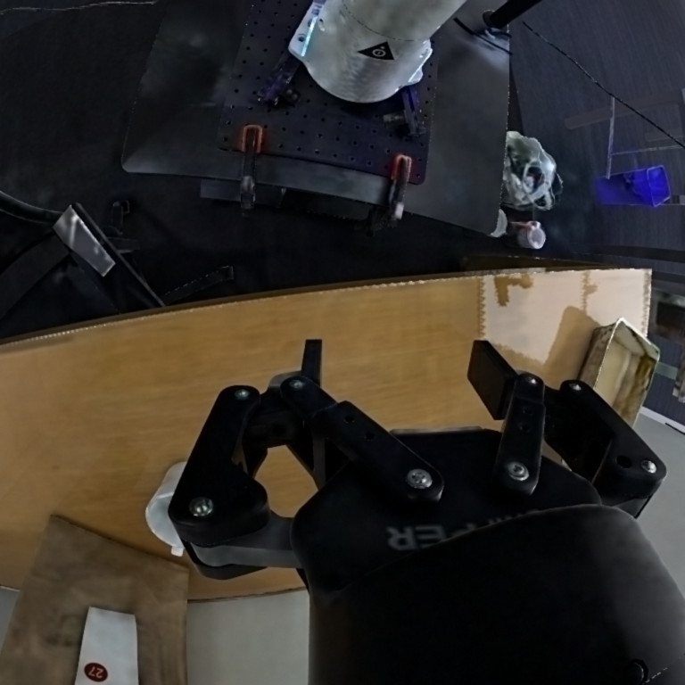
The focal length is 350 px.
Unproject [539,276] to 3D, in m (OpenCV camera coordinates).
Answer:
(0.318, -0.107, 0.504)

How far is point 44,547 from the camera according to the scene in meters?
0.333

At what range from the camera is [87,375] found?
0.377 metres

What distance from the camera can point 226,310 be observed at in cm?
40.6

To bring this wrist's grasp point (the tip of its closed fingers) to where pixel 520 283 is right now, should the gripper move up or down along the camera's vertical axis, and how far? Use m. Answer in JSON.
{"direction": "up", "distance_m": 0.096}

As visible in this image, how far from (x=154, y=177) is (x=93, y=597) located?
1183mm

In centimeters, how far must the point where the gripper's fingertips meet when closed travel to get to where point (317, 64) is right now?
39.2

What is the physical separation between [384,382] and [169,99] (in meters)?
0.509

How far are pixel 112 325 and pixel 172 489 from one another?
0.212m

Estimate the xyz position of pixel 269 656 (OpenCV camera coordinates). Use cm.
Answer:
(-11.7, 50.7, 40.3)

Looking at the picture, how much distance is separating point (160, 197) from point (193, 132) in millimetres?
779

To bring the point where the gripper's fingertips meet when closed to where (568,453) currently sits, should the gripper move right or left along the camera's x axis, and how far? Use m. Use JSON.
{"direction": "right", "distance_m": 0.062}

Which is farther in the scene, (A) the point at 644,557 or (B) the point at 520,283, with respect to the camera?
(B) the point at 520,283

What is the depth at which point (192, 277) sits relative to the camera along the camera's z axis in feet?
3.668

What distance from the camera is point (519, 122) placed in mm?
1258

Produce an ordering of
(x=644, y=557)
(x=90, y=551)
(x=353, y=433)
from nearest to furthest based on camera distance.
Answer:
(x=644, y=557)
(x=353, y=433)
(x=90, y=551)

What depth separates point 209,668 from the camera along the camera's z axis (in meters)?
0.368

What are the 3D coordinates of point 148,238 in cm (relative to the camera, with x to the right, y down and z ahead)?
(-66.2, -35.5, 104.7)

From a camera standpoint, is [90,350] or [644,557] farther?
[90,350]

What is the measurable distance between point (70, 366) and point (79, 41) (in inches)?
56.98

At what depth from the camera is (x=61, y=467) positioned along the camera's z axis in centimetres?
39.0

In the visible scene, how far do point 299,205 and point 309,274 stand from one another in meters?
0.257

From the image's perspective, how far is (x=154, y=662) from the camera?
286 millimetres

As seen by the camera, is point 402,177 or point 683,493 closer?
point 402,177

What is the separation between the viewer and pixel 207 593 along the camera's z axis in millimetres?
502

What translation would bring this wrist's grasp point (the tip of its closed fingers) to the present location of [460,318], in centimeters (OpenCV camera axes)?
(14.2, -3.8, 31.1)

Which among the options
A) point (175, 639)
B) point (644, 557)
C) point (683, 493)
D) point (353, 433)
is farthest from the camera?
point (683, 493)
